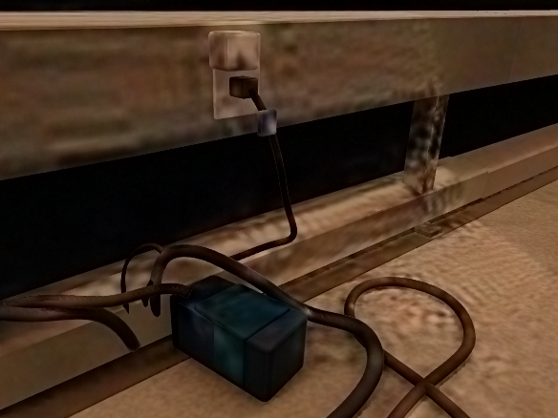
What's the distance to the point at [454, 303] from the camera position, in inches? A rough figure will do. Close to 27 inches.
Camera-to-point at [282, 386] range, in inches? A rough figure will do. It's 21 inches away.
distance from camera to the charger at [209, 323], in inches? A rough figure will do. 20 inches or so.
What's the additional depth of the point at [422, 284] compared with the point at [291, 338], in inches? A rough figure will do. Close to 8 inches.
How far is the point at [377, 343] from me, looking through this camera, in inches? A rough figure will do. The depth is 22 inches.
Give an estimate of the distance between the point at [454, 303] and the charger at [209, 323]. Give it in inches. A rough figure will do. Roughly 14 inches.
